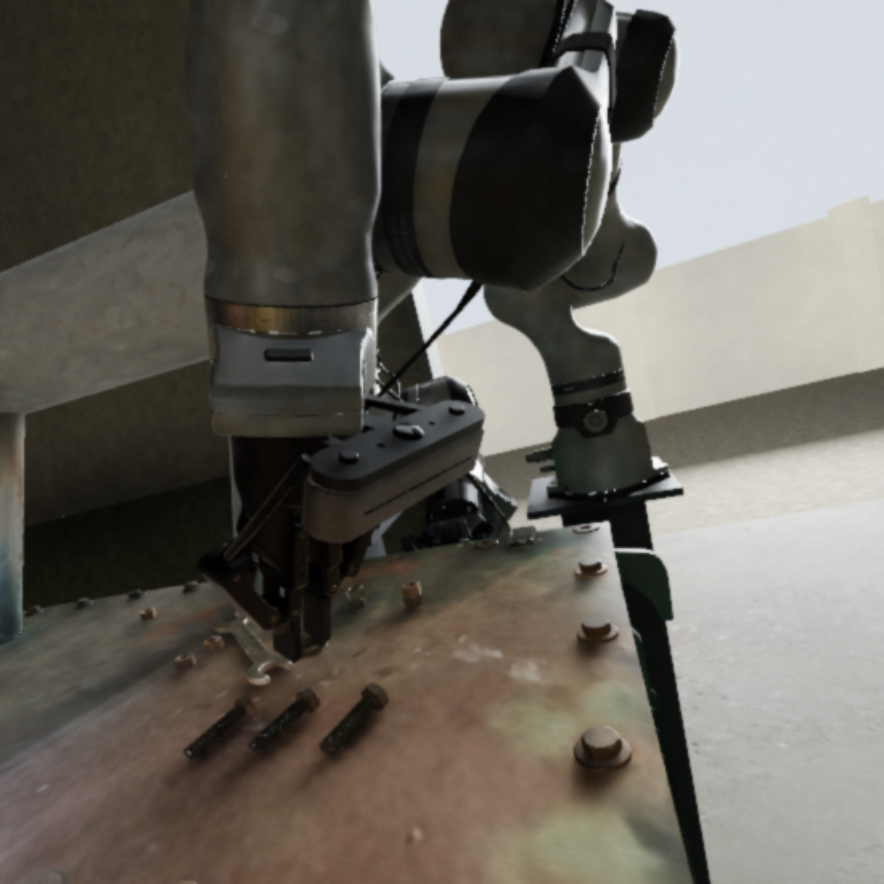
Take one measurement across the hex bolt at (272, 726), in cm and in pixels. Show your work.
True size ≈ 4.6 cm
Edge pixels: (247, 747), (314, 694)
Apparent size = sqrt((314 - 247)^2 + (747 - 694)^2) = 85 px
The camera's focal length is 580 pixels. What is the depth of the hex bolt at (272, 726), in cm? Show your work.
Depth = focal length * true size / apparent size = 580 * 4.6 / 85 = 31.4 cm
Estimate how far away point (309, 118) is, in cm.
22.7
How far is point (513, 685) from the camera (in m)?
0.320
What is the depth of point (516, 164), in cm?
25.6
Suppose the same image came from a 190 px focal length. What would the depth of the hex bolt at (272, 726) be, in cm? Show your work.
Depth = focal length * true size / apparent size = 190 * 4.6 / 85 = 10.3 cm
